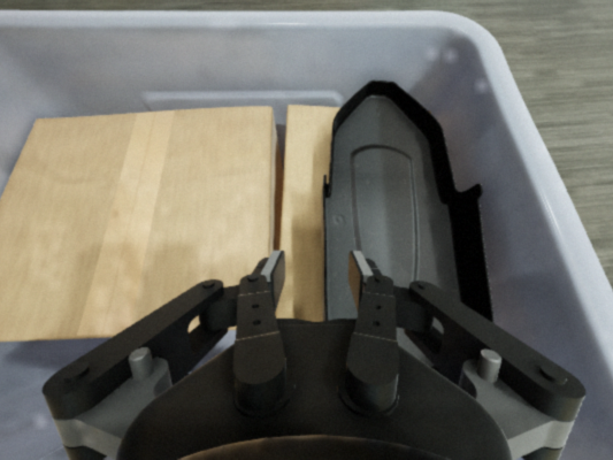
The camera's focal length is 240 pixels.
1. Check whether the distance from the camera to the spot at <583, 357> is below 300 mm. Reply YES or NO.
YES
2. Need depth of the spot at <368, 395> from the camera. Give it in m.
0.051 m
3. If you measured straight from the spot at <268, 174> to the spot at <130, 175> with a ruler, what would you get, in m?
0.155 m
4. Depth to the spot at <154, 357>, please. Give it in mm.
78 mm
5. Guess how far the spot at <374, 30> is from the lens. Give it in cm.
25.6 cm
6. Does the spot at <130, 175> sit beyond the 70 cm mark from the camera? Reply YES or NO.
NO
